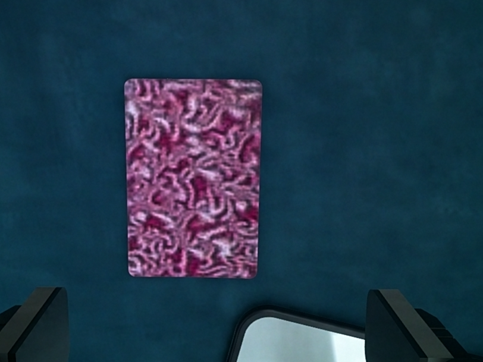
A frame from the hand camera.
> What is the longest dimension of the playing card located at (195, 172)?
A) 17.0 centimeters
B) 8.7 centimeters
B
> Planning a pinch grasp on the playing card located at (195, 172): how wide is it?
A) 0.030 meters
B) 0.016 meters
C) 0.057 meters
C
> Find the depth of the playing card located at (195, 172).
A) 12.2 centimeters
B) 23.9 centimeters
B
